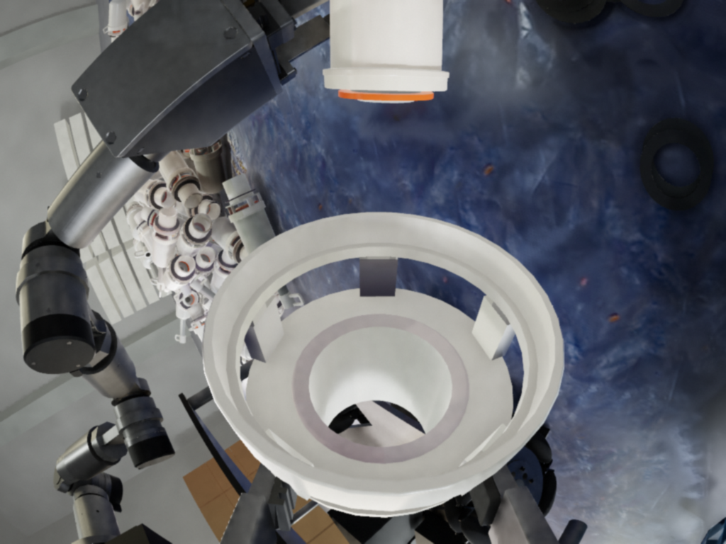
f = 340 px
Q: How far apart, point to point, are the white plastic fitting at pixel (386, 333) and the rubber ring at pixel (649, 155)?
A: Approx. 25.3 cm
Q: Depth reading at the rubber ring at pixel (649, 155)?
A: Approx. 18.5 cm
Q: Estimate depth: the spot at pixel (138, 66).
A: Approx. 9.3 cm
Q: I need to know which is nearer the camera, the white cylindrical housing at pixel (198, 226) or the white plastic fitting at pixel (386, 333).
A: The white plastic fitting
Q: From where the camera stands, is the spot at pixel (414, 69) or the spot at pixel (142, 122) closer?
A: The spot at pixel (142, 122)
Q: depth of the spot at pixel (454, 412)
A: Approx. 8.4 cm
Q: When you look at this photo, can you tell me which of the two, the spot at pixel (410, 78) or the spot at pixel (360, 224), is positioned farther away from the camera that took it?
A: The spot at pixel (410, 78)
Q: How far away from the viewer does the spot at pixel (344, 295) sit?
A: Approx. 12.1 cm
